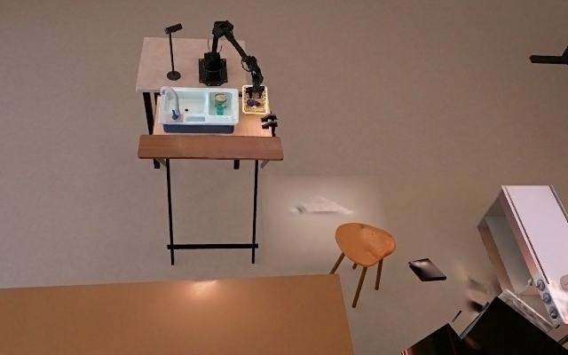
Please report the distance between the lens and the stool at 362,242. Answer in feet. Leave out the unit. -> 8.5
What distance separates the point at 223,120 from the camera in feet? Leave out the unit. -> 8.2
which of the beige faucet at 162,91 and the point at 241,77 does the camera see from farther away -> point at 241,77
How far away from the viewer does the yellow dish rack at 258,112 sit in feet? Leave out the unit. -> 8.7
